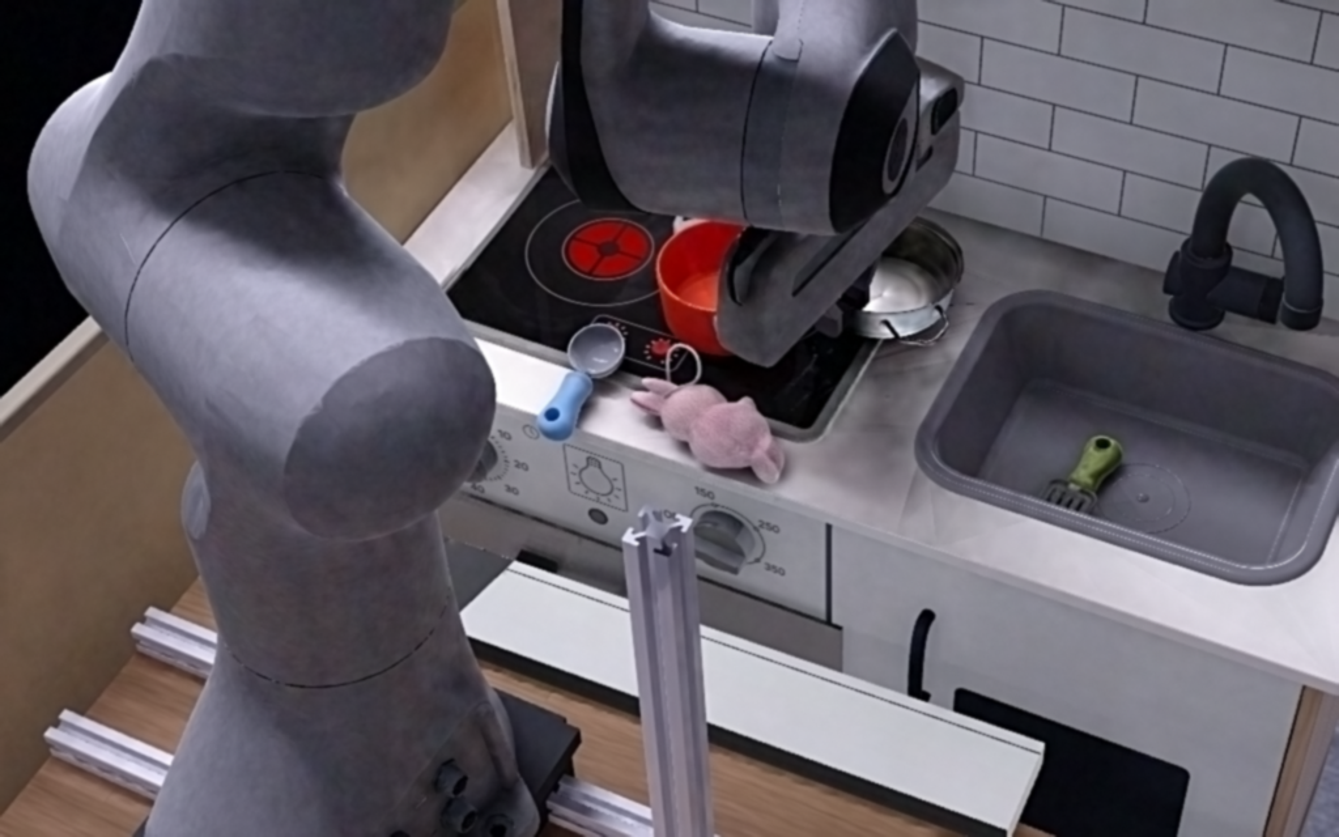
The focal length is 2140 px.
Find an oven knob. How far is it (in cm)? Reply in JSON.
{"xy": [721, 536], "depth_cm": 128.0}
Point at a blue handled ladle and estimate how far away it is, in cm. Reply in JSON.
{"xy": [595, 360], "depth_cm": 131.5}
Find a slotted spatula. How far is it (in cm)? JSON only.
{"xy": [1083, 491], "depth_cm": 129.0}
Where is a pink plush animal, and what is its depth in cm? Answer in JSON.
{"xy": [696, 420], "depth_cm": 124.7}
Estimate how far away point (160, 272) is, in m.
0.814
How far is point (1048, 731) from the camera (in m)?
1.282
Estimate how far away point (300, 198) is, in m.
0.823
